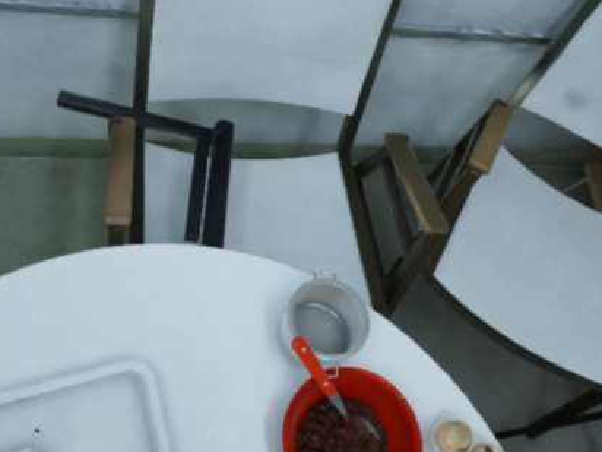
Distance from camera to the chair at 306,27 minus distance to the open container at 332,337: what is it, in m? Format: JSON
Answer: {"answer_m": 0.33}
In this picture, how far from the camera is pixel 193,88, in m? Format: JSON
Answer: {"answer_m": 1.31}
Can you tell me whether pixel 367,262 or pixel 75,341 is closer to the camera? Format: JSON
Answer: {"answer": "pixel 75,341"}
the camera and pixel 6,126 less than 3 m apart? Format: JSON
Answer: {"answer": true}
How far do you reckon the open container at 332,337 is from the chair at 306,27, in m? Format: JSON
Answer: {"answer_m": 0.60}
